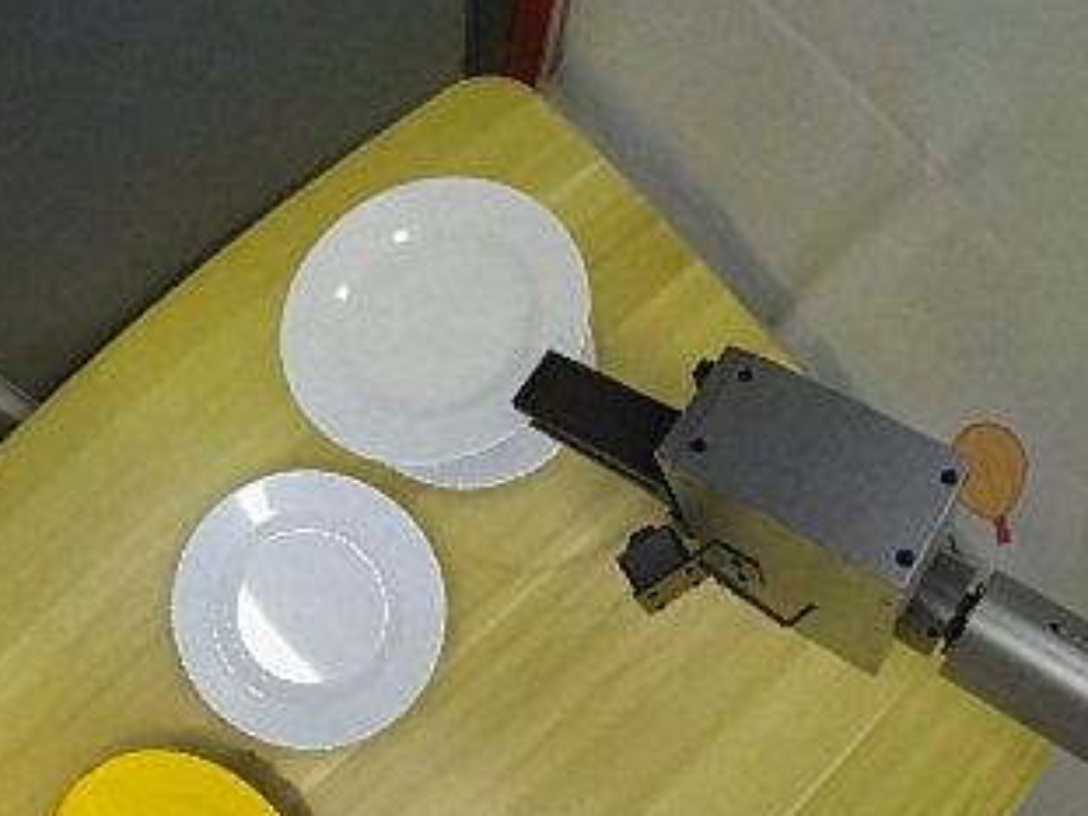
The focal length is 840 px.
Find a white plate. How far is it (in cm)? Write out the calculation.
Position in the image: (418, 330)
Edge pixels: (341, 444), (524, 195)
Span in the image = sqrt((524 - 341)**2 + (444 - 195)**2) = 309 px
Real span ~ 14.3 cm
Distance from the camera = focal length * real span / span in the image = 840 * 14.3 / 309 = 38.9 cm
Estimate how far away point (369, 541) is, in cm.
43.0
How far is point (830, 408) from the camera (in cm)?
23.2
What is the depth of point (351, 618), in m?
0.426
